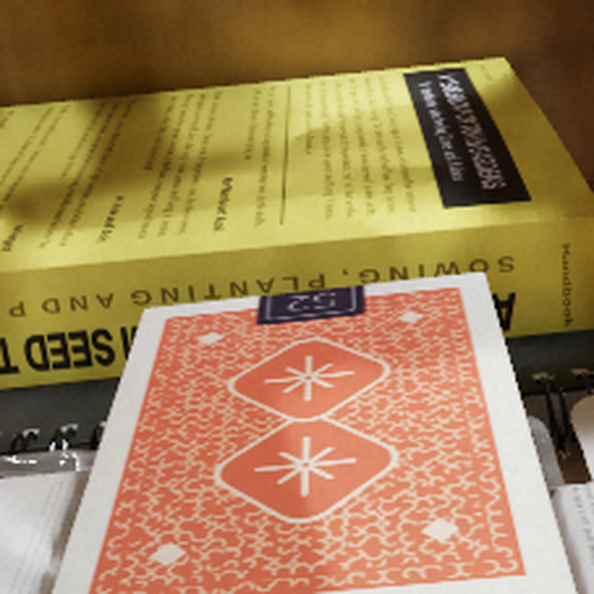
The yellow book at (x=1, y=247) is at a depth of 27 cm.
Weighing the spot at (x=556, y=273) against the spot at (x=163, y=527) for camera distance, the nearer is the spot at (x=163, y=527).
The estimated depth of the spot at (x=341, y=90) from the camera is 36 cm.
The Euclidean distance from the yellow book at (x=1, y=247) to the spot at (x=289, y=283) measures 7 cm.
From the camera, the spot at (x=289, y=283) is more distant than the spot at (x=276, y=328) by 5 cm.
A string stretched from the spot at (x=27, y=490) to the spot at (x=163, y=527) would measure 6 cm.
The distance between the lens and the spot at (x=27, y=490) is 21 cm.
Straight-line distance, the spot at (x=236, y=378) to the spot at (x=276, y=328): 2 cm.
